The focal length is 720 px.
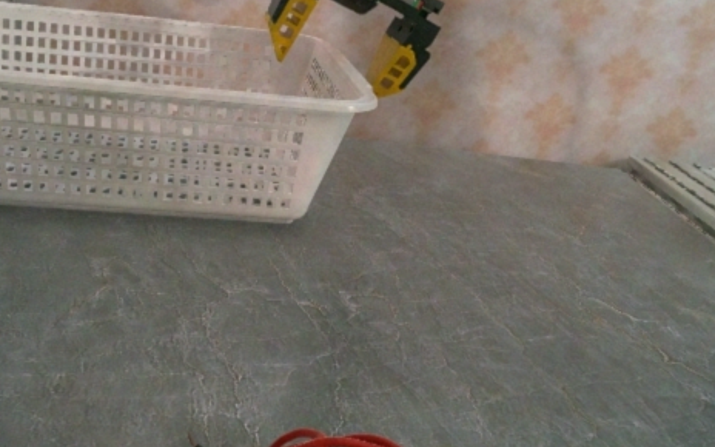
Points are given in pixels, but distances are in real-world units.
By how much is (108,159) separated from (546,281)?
356mm

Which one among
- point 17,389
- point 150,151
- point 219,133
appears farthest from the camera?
point 219,133

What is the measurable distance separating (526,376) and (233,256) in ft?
0.646

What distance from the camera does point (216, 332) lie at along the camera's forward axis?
38.7cm

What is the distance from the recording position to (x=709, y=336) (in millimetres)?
485

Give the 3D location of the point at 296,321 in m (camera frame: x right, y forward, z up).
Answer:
(-0.036, 0.413, -0.057)

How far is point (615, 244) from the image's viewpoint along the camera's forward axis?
0.607 metres

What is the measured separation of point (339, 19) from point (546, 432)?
0.547 metres

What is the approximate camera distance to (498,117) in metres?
0.852

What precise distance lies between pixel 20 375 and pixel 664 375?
13.78 inches

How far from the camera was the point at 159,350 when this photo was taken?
1.189ft

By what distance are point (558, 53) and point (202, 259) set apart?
1.754 ft

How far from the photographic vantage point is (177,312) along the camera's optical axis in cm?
39.9

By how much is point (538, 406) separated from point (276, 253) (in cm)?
19.7

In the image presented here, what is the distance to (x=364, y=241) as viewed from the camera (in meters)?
0.530

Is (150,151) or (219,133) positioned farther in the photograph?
(219,133)

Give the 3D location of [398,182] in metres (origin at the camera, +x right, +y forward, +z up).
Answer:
(0.036, 0.661, 0.037)

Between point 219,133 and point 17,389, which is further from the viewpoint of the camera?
point 219,133

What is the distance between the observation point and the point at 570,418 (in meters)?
0.375

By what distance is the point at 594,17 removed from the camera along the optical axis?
0.818 metres

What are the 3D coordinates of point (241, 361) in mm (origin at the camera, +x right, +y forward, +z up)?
(-61, 367, -72)

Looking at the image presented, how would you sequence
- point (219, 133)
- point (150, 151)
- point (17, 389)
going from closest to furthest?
point (17, 389)
point (150, 151)
point (219, 133)

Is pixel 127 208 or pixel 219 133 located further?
pixel 219 133
